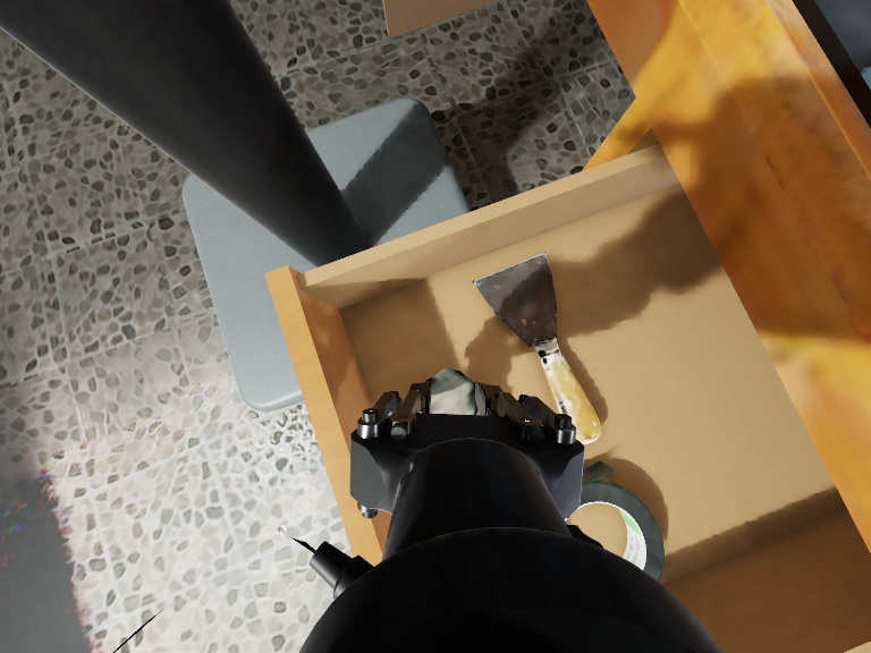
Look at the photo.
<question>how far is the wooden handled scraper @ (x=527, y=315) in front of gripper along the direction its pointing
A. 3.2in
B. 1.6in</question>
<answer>B</answer>
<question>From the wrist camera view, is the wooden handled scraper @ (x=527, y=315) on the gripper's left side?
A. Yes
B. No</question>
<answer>B</answer>
